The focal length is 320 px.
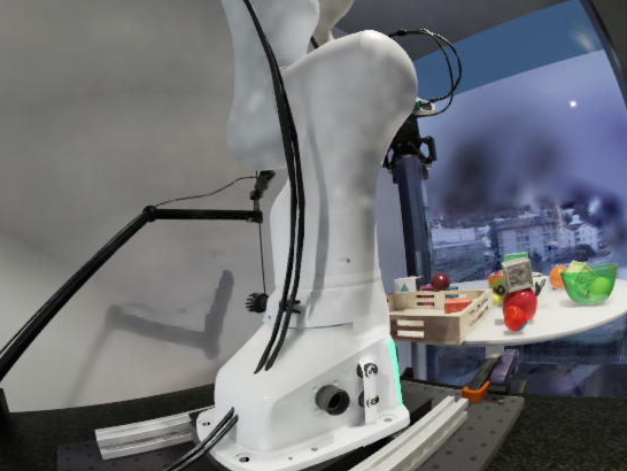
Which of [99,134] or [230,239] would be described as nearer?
[99,134]

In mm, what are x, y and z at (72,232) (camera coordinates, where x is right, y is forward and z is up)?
(-724, 785, 8)

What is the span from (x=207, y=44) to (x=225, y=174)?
1.917 ft

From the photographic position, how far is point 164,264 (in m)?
0.977

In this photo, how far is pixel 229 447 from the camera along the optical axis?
0.225m

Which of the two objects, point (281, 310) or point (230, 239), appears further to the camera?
point (230, 239)

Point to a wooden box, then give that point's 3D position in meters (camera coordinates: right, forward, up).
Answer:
(419, 317), at (0.187, 0.537, -0.145)

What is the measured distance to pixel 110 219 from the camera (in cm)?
87.1

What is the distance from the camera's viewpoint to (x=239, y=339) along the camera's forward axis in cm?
112.2

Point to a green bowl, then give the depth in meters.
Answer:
(589, 285), 0.507 meters

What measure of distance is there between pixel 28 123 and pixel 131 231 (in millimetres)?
591

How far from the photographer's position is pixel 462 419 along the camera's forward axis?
0.277 m

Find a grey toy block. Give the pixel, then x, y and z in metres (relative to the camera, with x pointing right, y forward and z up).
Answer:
(516, 273), at (0.390, 0.535, -0.074)

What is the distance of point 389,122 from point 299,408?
0.846 ft

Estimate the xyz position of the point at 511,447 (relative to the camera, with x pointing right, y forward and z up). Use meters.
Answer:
(0.197, 0.230, -0.210)

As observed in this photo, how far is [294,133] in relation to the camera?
255 mm

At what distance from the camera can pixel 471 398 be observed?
0.322m

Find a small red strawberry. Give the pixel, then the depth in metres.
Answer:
(512, 316), 0.478 metres

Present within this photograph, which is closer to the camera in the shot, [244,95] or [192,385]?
[244,95]

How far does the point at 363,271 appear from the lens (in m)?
0.295

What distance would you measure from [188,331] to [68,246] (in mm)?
485
